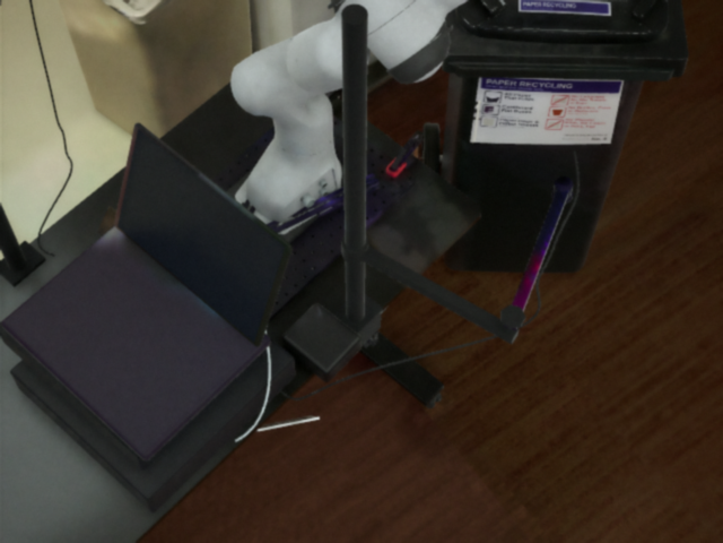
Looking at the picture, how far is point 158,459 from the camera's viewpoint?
2214mm

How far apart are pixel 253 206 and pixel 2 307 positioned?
514 millimetres

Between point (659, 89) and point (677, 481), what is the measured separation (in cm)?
119.3

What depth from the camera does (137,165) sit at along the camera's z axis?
88.07 inches

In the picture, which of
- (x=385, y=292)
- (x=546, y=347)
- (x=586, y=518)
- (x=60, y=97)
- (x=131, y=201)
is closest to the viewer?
(x=131, y=201)

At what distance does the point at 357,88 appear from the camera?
180.5 cm

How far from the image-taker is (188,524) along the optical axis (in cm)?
308.0

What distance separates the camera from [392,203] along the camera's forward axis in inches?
100.59

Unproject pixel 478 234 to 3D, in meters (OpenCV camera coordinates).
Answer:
(0.293, -0.092, 3.240)

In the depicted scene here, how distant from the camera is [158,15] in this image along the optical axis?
10.078 ft

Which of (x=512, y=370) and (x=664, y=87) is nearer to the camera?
(x=512, y=370)

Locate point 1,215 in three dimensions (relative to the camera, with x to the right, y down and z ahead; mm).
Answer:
(-646, -100, 2319)

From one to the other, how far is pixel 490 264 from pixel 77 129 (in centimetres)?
123.4

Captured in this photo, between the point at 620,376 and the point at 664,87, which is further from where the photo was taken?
the point at 664,87

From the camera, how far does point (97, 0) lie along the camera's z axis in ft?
10.183

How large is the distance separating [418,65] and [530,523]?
4.836 feet

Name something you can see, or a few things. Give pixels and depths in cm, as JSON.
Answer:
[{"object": "laptop", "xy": [106, 317], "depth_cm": 225.1}, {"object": "clamp", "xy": [400, 158], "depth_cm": 257.3}]

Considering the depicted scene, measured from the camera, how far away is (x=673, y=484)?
3133 mm
